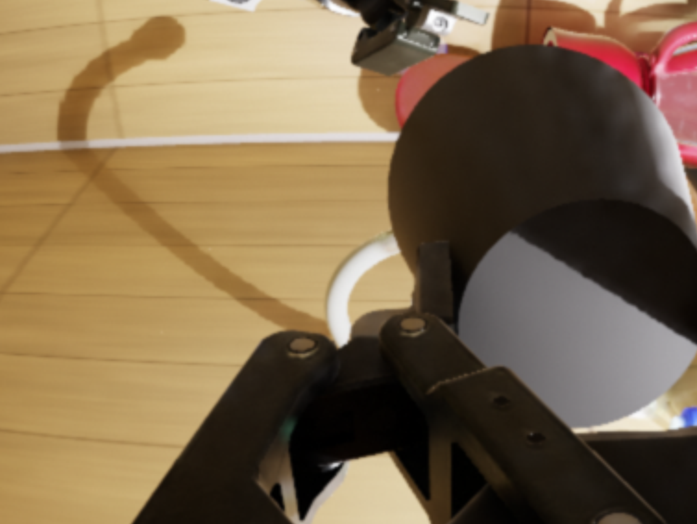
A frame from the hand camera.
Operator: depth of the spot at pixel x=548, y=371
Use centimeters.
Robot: 15.2
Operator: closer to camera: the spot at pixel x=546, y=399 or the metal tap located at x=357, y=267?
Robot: spot at pixel x=546, y=399
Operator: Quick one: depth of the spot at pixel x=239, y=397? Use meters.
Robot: 0.105
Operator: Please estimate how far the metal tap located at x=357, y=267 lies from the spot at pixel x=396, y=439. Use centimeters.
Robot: 32.4
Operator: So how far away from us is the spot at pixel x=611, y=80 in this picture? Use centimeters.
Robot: 18.4
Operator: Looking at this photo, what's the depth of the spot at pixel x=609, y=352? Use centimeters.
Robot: 15.0
